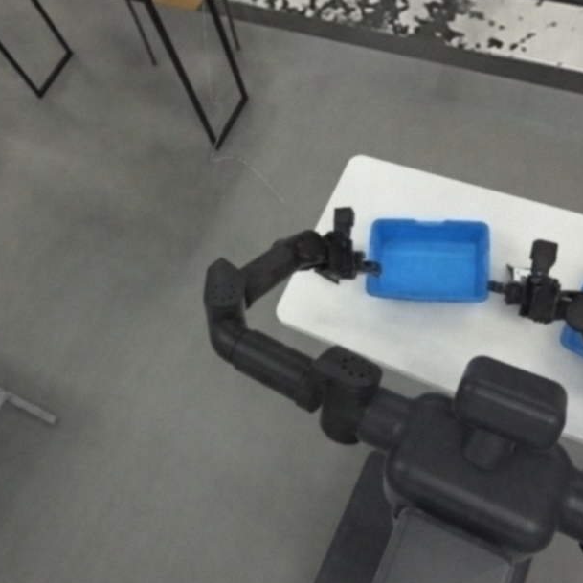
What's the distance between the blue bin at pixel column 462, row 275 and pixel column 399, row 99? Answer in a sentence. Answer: I'd say 1.5 m.
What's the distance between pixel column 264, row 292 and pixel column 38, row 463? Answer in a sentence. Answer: I'd say 1.7 m.
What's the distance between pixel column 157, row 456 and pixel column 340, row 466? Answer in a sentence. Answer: I'd say 0.7 m.
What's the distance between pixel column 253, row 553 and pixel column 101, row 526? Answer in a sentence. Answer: I'd say 0.6 m.
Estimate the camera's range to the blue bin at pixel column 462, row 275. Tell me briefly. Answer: Maybe 1.7 m.
